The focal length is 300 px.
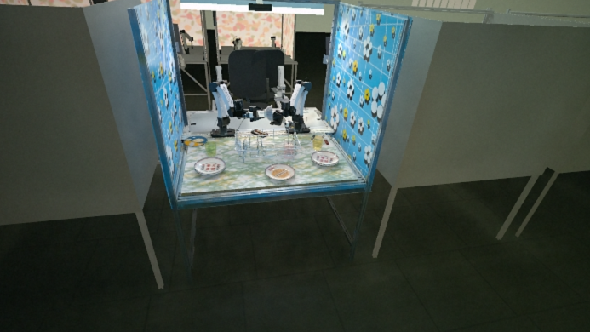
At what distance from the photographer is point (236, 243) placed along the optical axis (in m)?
2.387

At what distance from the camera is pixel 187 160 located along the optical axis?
2000 mm

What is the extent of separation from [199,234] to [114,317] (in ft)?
2.652

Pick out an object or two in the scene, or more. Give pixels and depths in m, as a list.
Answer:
- white plate (283, 169): 1.952 m

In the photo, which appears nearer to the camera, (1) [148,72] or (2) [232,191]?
(1) [148,72]

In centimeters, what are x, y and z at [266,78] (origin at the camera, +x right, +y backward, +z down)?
(-36.5, -384.1, -112.5)

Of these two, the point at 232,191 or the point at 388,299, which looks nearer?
the point at 232,191

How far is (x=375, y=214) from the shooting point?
2.812 meters

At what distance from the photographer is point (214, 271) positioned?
7.047 ft

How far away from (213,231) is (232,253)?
303 mm

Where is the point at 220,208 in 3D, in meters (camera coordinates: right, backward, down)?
(-0.701, -2.744, 0.403)

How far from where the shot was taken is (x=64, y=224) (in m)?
2.461

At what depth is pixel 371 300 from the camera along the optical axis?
6.627 feet

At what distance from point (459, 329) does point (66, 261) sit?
9.068 feet

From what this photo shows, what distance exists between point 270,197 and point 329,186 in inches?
14.97

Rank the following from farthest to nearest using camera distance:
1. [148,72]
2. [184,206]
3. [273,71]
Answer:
[273,71]
[184,206]
[148,72]

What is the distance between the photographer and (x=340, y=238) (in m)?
2.504

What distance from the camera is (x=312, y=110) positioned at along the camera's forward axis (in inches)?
115.63
